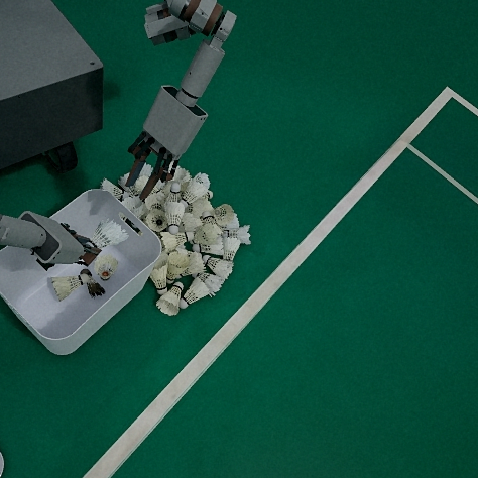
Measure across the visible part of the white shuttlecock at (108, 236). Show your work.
True size ≈ 5.9 cm
Edges: (101, 248), (117, 224)
Size in pixels = sqrt((117 - 101)^2 + (248 - 224)^2) = 29 px
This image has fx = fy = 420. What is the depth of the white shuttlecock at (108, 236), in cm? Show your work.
Depth = focal length * true size / size in pixels = 420 * 5.9 / 29 = 85.4 cm
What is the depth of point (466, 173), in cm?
160.1
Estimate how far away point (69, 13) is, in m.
1.528
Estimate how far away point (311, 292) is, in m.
1.220
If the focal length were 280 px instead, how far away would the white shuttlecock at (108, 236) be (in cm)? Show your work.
Depth = focal length * true size / size in pixels = 280 * 5.9 / 29 = 57.0 cm
